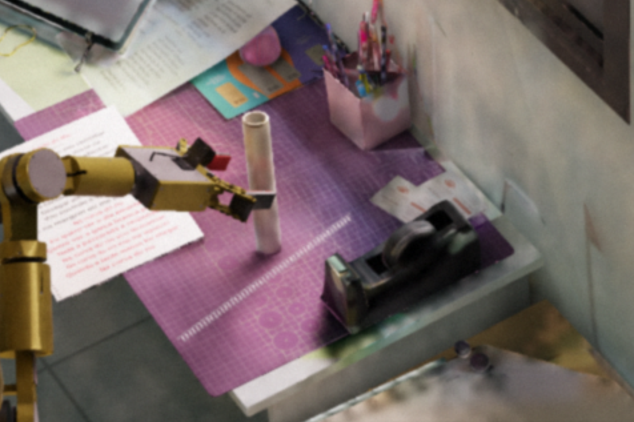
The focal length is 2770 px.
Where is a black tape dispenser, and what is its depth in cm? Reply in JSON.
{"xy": [453, 249], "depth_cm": 350.4}
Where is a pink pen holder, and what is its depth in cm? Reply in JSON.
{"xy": [364, 115], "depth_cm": 369.5}
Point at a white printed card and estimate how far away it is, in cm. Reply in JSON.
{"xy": [456, 193], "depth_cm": 367.0}
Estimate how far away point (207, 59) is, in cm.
386.4
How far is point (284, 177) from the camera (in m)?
3.712
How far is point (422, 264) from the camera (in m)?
3.501
